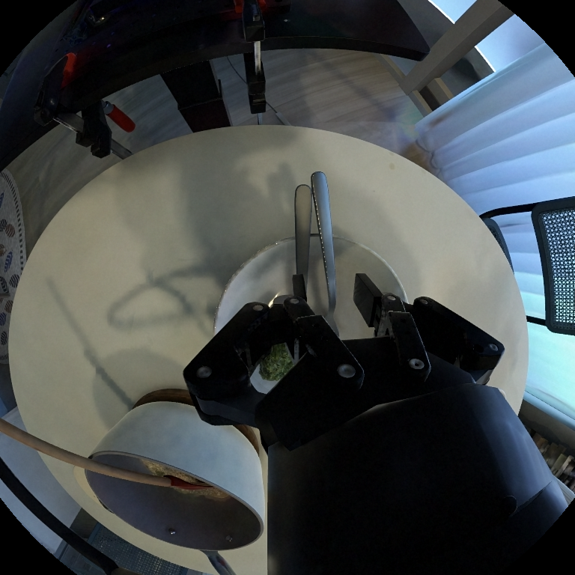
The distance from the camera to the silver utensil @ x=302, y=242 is 19 cm.
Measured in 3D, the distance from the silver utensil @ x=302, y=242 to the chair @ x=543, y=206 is 74 cm.
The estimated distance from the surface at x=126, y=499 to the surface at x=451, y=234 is 55 cm.
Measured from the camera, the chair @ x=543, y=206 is 38 cm away.
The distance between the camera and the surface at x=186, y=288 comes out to 24 cm.
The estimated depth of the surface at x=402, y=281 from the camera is 26 cm.
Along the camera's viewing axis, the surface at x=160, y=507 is 21 cm out.
